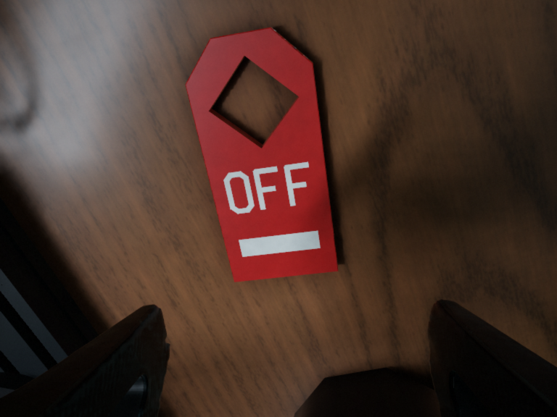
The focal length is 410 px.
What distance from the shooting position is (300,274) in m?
0.169

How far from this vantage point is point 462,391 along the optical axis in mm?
80

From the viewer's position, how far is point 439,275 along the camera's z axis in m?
0.172

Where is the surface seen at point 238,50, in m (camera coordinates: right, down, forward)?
(-0.013, -0.052, 0.134)

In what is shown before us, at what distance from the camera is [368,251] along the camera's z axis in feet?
0.555

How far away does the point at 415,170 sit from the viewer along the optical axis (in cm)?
15.3

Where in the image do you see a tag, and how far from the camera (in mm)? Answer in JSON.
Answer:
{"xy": [288, 218], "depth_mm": 159}

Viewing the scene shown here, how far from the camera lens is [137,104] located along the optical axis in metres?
0.149

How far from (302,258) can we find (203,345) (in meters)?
0.071

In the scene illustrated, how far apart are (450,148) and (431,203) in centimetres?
2.3

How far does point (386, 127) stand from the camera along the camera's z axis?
0.483 feet

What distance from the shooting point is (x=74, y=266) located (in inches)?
7.11

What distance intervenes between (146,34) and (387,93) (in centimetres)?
8.5

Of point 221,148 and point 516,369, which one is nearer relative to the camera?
point 516,369

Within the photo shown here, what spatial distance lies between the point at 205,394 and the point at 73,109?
149 mm

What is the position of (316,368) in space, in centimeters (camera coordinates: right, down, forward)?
(1.8, 7.8, 19.8)

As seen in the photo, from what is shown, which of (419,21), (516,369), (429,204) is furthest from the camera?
(429,204)

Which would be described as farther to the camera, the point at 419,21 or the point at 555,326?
the point at 555,326
